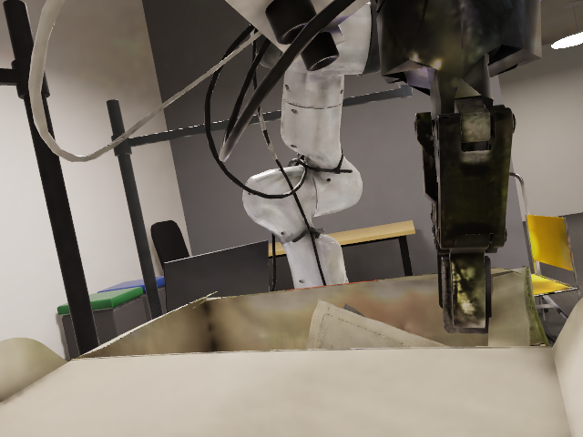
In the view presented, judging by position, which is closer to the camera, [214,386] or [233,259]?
[214,386]

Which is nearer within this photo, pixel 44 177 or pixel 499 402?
pixel 499 402

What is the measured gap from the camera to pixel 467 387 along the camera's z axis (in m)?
0.138

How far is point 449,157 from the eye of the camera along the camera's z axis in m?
0.170

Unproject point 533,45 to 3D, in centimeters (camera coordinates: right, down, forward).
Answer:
(10.8, -7.7, 20.0)

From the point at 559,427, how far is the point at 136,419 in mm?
136

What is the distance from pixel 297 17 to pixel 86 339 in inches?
27.16

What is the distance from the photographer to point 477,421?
0.118 meters

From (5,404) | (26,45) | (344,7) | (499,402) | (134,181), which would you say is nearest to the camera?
(499,402)

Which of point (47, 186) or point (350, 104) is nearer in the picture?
point (47, 186)

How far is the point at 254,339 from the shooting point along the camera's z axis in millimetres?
369

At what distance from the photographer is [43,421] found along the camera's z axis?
7.27 inches

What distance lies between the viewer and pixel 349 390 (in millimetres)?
151

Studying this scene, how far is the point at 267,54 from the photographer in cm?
65.3

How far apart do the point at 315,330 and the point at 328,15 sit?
0.163m

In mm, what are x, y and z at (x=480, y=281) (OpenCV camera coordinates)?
(85, 29, 203)

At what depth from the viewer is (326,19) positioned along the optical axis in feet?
0.555

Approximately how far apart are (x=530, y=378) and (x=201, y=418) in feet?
0.349

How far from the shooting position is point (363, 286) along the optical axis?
0.325 meters

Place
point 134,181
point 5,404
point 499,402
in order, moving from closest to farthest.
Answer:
point 499,402 → point 5,404 → point 134,181

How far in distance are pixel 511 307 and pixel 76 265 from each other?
68.9 cm

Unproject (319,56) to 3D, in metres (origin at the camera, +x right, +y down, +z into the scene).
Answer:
(0.016, -0.094, 0.260)

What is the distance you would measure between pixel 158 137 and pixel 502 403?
1.212m
